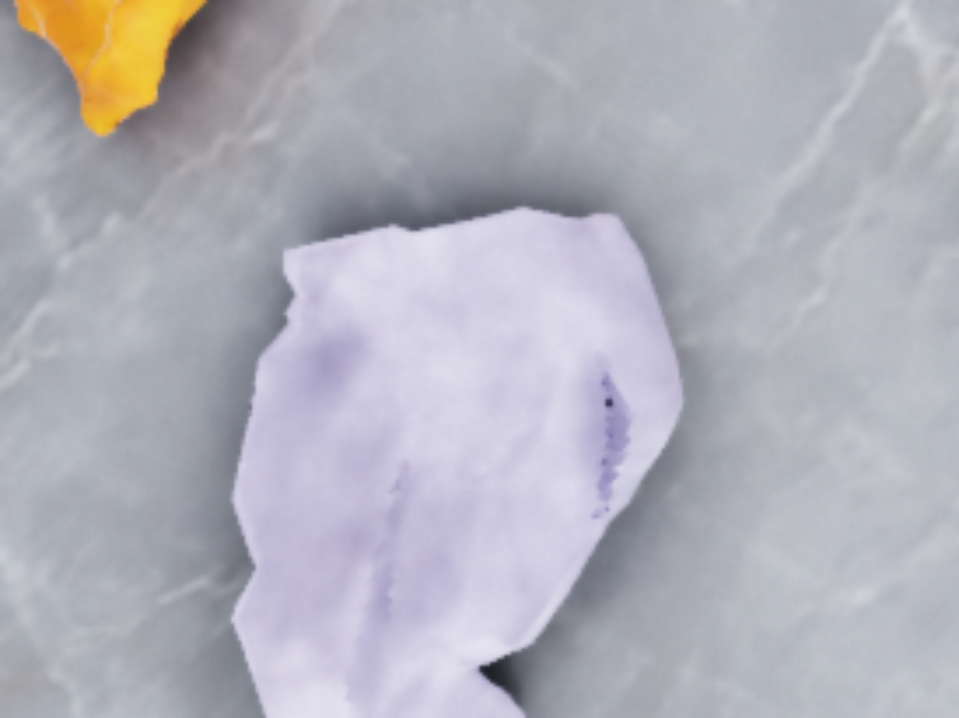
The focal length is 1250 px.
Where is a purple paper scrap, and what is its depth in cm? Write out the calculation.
Location: (414, 569)
Edge pixels: (238, 471), (639, 482)
Apparent size = √((639 − 238)² + (482 − 471)²) = 401 px
Physical size ≈ 4.7 cm
Depth = focal length × physical size / apparent size = 1250 × 4.7 / 401 = 14.7 cm
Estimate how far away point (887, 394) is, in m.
0.159
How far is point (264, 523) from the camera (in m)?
0.143
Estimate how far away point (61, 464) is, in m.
0.157
